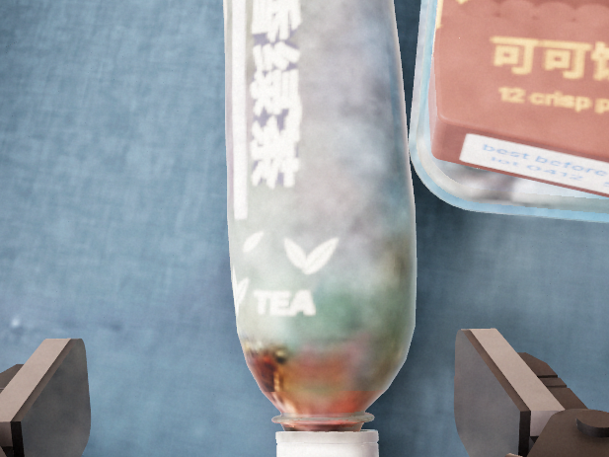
Across and up/down, how far is the spot at x=593, y=212 from where the TCP is pointing?
Answer: 0.088m to the right, then 0.021m up
Tell me whether the jaws would still fall short of the spot at x=371, y=328 once pushed 0.1m along their axis. Answer yes or no.
Answer: no
For the gripper to line up with the spot at x=336, y=403, what vertical move in the end effector's frame is needed?
Answer: 0.033m down
left or right to line up w/ the spot at x=371, y=328?
Answer: right
Need the left-right offset of the spot at x=336, y=403 wrt the fingertips.
Answer: 0.019m to the right
If the hand keeps moving straight where it points, how far until the fingertips are level with the spot at x=593, y=212?
Answer: 0.060m
How far ahead of the fingertips is the spot at x=336, y=403, measured along the gripper's pointing direction?
Answer: 0.056m
